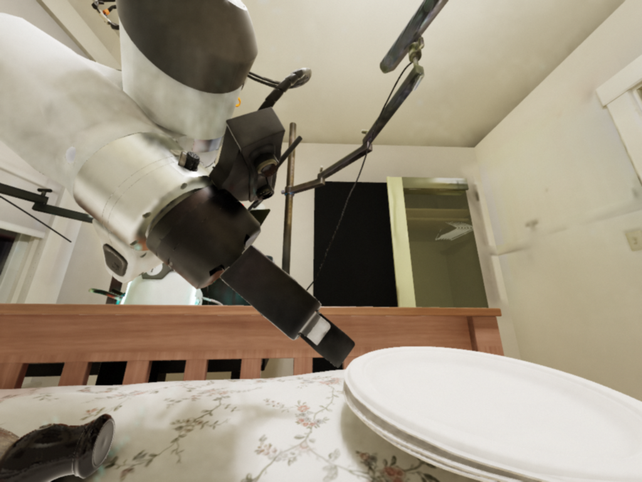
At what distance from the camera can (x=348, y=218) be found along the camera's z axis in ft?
6.64

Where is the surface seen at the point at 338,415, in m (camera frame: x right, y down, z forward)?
(0.019, 0.190, 0.241)

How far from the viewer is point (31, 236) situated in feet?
3.21

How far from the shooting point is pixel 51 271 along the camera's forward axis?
3.317ft

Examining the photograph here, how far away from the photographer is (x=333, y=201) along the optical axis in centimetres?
206.6

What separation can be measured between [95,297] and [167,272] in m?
1.19

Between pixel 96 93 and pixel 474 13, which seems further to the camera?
pixel 474 13

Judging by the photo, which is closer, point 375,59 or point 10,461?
point 10,461

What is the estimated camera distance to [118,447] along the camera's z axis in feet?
0.62

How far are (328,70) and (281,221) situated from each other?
3.892ft

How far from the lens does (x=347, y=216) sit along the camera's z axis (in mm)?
2028

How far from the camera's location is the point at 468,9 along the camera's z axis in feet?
4.02

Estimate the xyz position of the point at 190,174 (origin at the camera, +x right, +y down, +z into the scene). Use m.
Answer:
(-0.097, -0.050, 0.164)

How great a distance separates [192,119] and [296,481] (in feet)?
1.01

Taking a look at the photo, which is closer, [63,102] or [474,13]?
[63,102]

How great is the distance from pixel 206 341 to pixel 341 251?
5.143 feet

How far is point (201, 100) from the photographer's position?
194 millimetres
